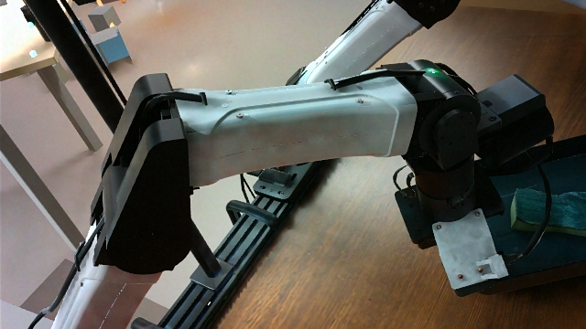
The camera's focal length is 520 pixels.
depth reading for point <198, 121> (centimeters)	35
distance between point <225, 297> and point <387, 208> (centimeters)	27
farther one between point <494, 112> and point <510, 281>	point <510, 281>
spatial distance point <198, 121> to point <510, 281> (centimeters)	42
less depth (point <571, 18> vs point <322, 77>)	point <322, 77>
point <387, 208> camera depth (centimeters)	77
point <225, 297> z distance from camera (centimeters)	72
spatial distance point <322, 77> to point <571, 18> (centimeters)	61
